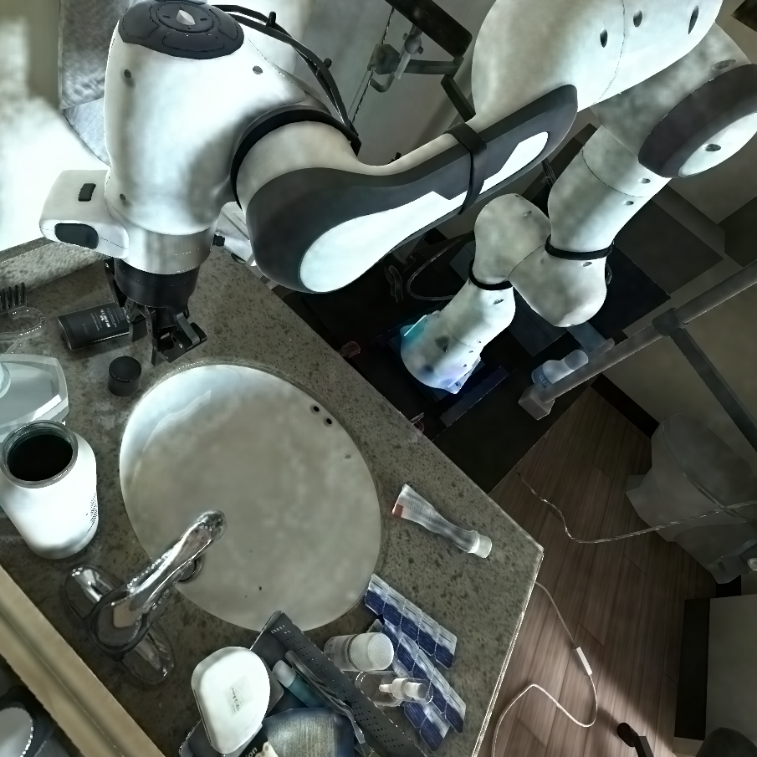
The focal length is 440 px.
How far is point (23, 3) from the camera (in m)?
0.42
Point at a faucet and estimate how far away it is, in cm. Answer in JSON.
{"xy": [118, 623], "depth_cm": 41.6}
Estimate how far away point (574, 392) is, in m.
1.22
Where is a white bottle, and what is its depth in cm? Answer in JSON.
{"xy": [60, 514], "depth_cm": 35.9}
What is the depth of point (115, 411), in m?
0.61
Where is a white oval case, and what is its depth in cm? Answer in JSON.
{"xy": [241, 699], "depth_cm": 43.1}
